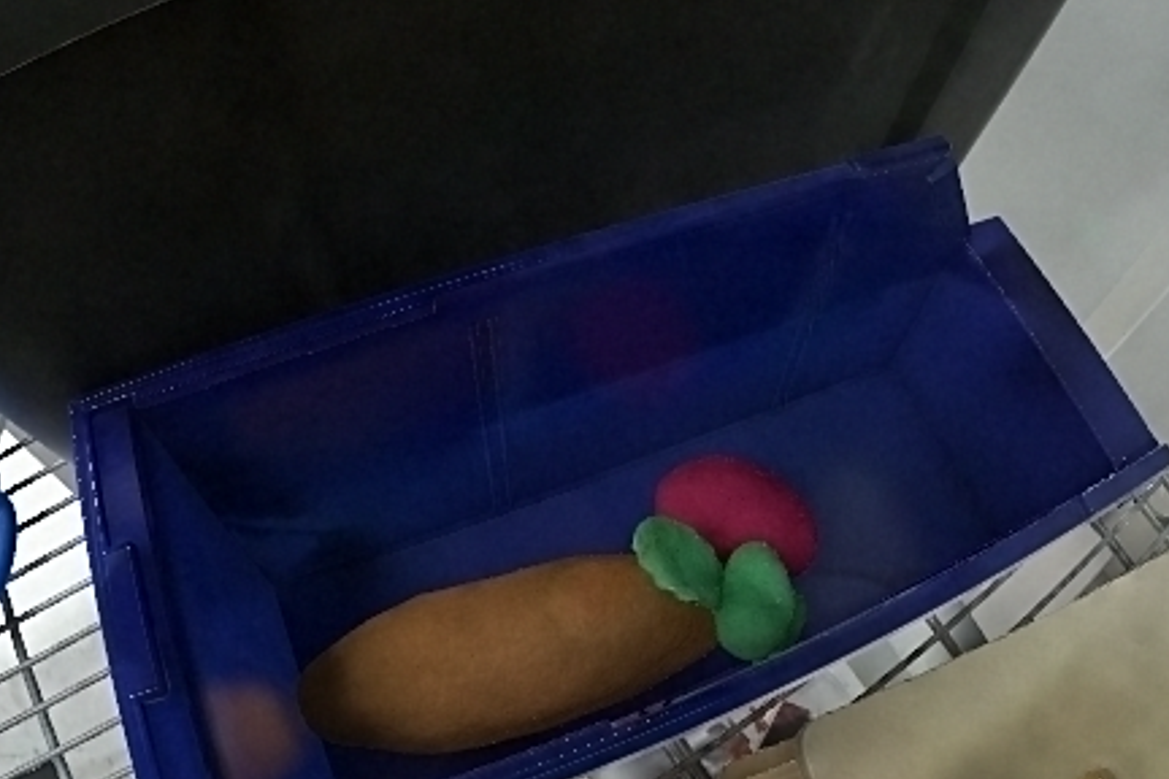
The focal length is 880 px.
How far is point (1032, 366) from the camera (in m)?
0.30
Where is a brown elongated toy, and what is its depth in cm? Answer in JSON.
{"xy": [575, 645], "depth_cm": 25.2}
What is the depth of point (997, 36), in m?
0.31
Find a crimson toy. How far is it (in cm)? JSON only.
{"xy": [704, 528], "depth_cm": 28.7}
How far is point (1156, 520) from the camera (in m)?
0.37
